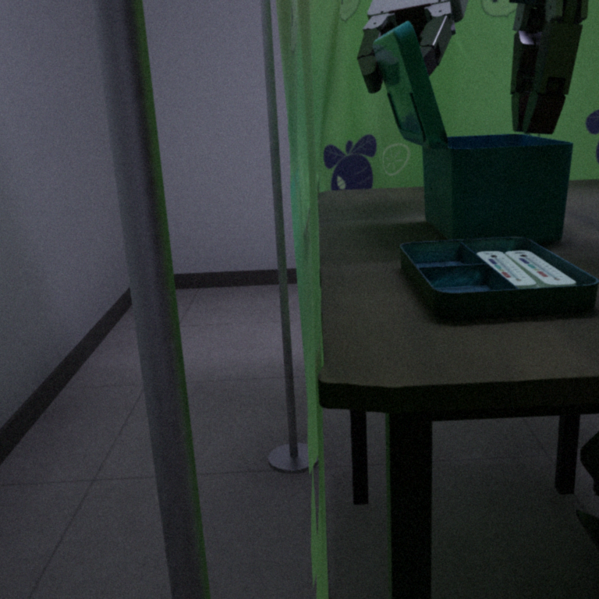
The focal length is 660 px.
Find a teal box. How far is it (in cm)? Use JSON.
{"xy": [508, 168], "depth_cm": 84.4}
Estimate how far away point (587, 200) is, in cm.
120.4
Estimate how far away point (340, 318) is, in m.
0.63
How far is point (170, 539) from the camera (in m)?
0.37
